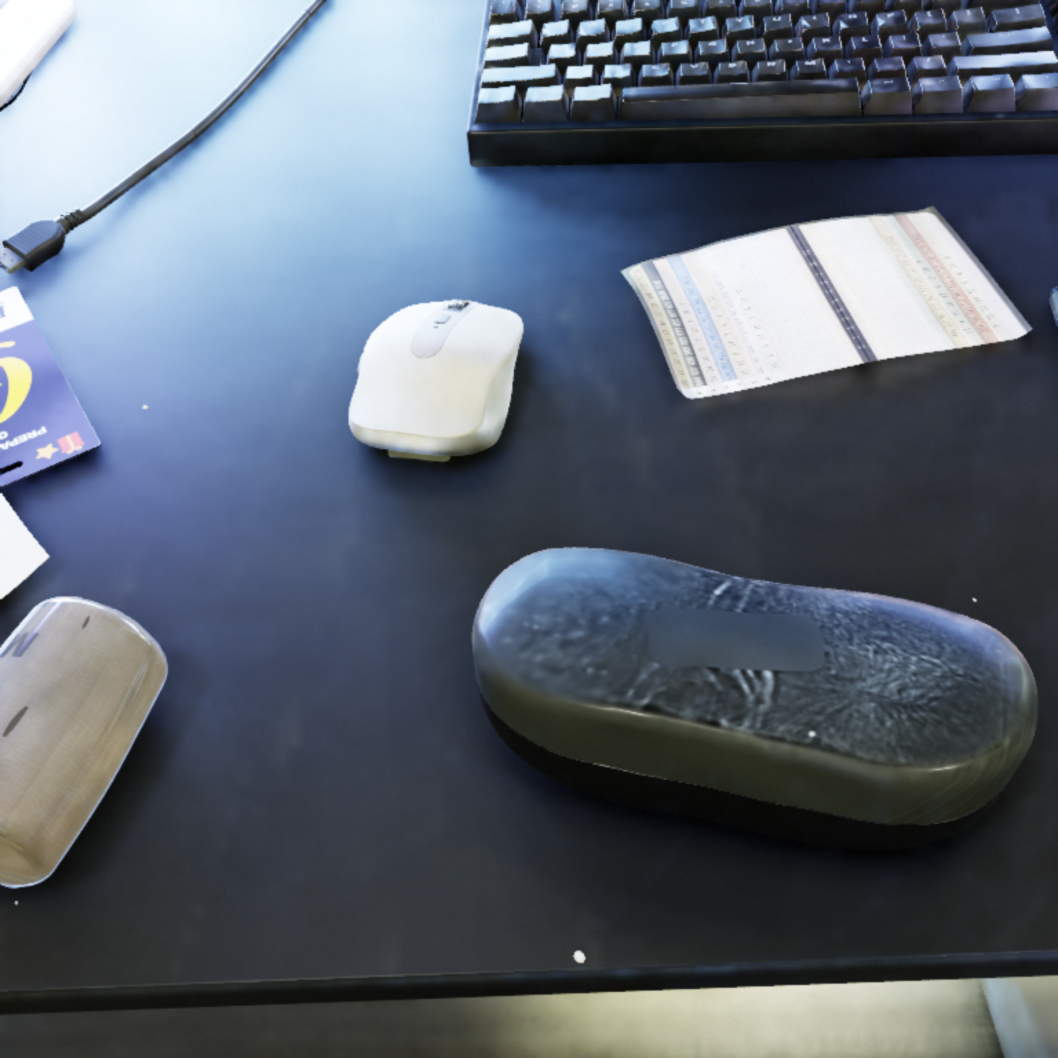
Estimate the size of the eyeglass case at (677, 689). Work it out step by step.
Real size ~ 15.8 cm
Edges: (474, 655), (1027, 750)
Size in pixels = sqrt((1027 - 474)**2 + (750 - 655)**2) = 561 px
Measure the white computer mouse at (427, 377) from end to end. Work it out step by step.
Real size ~ 6.2 cm
Edges: (358, 365), (510, 393)
Size in pixels = sqrt((510 - 358)**2 + (393 - 365)**2) = 155 px
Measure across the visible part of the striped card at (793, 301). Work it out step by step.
Real size ~ 15.0 cm
Edges: (653, 328), (983, 266)
Size in pixels = sqrt((983 - 653)**2 + (328 - 266)**2) = 336 px
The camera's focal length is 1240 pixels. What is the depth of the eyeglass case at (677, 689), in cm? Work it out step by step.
Depth = focal length * real size / size in pixels = 1240 * 15.8 / 561 = 34.9 cm
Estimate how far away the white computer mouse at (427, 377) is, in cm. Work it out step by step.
Depth = focal length * real size / size in pixels = 1240 * 6.2 / 155 = 49.6 cm
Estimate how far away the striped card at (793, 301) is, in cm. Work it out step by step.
Depth = focal length * real size / size in pixels = 1240 * 15.0 / 336 = 55.4 cm
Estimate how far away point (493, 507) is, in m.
0.472
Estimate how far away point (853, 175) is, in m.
0.603
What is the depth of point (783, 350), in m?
0.515
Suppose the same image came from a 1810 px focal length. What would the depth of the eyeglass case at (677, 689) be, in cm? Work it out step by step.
Depth = focal length * real size / size in pixels = 1810 * 15.8 / 561 = 51.0 cm
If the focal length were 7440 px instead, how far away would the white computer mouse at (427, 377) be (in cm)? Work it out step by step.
Depth = focal length * real size / size in pixels = 7440 * 6.2 / 155 = 297.6 cm
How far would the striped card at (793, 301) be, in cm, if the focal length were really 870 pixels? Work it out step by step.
Depth = focal length * real size / size in pixels = 870 * 15.0 / 336 = 38.8 cm
